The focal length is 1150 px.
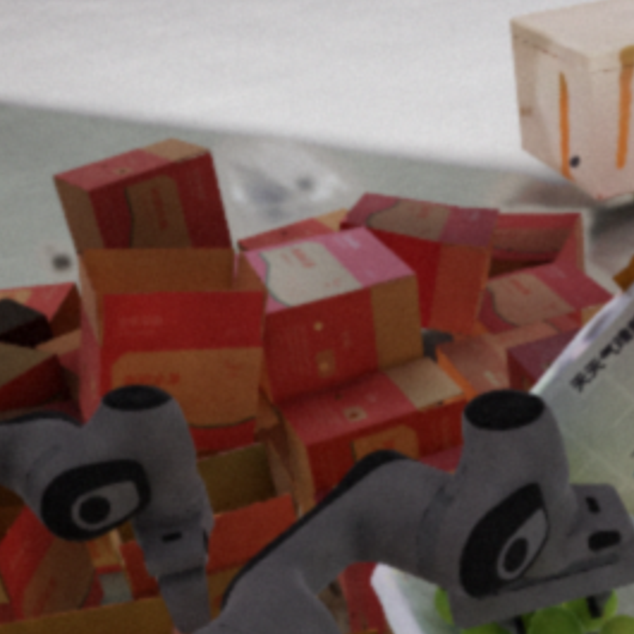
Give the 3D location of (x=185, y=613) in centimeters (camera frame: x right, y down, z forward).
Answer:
(-14.1, 31.6, 121.8)

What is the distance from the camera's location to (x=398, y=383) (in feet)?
6.364

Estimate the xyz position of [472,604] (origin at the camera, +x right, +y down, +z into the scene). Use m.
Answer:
(0.148, 0.274, 1.071)

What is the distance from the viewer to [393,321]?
1.964 metres

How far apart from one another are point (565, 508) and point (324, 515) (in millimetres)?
221

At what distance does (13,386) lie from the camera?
2162 millimetres

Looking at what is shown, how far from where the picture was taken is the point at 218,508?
181.2cm

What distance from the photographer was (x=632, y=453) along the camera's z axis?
4.105ft

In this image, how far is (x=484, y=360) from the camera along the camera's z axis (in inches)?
84.80

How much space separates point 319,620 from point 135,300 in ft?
3.371

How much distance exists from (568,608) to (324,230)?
5.283 feet

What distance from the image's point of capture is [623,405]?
1.228 metres

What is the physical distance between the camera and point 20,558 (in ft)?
5.599

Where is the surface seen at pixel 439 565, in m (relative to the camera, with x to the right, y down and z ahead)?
(0.099, 0.203, 0.922)

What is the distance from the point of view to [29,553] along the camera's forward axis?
5.695 ft
